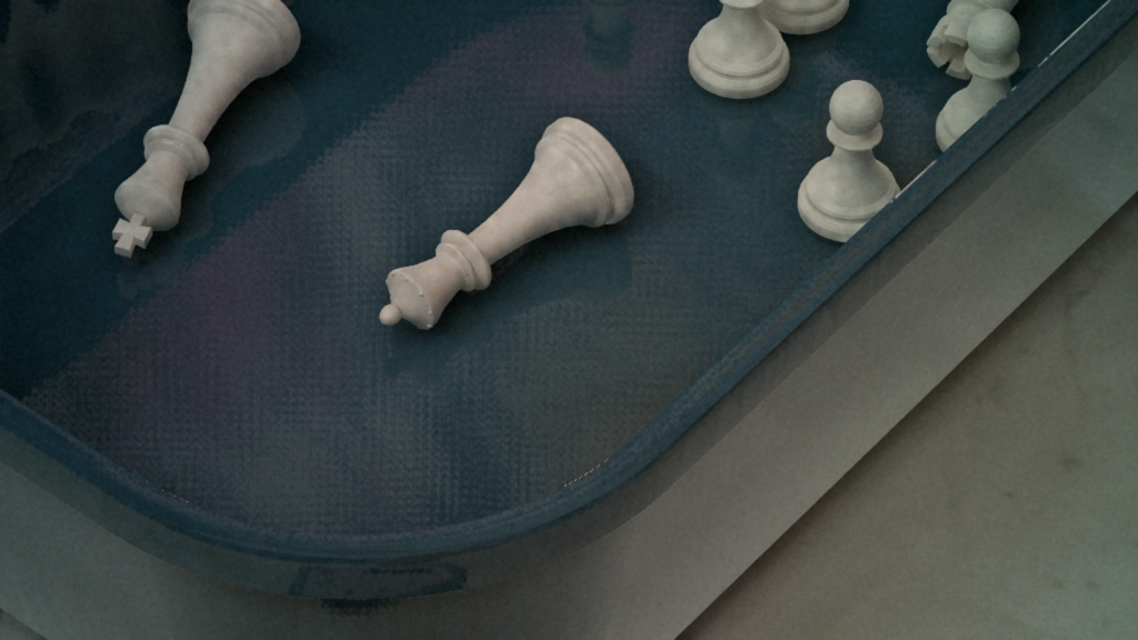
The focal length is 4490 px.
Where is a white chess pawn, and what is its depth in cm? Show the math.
Position in the image: (751, 62)
Endpoints: (689, 49), (787, 49)
Size in the image = 787 - 689 = 98 px
Real size ~ 1.6 cm
Distance from the camera = focal length * real size / size in the image = 4490 * 1.6 / 98 = 73.3 cm
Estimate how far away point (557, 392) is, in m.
0.671
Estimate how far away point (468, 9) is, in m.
0.730
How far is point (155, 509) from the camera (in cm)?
56.9
